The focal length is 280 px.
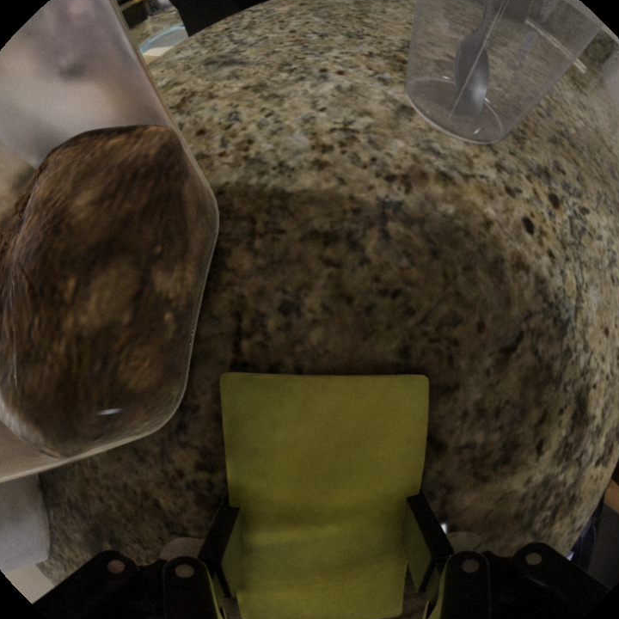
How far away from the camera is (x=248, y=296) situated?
4.29 inches

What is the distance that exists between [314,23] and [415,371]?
0.950 ft

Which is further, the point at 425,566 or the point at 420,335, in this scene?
the point at 420,335

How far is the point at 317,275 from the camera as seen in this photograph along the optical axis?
0.361 ft

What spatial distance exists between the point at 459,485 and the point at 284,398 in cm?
8.6

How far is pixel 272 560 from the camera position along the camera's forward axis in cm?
7.2

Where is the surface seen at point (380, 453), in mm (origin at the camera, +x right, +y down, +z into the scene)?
(23, 47, 82)

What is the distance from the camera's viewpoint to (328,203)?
0.117 metres

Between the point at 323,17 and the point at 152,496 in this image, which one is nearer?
the point at 152,496

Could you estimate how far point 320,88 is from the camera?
0.441 ft

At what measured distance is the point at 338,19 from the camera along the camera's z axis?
0.162m

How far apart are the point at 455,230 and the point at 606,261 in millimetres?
132

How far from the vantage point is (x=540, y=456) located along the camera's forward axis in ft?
0.298

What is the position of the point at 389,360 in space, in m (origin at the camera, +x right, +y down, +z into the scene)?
(0.030, 0.019, 0.103)

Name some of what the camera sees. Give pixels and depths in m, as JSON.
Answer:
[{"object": "yellow sponge", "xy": [340, 563], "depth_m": 0.073}]

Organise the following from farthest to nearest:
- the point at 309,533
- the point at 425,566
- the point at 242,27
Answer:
the point at 242,27
the point at 309,533
the point at 425,566

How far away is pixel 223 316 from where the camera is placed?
0.107 meters

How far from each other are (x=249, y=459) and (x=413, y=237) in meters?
0.107
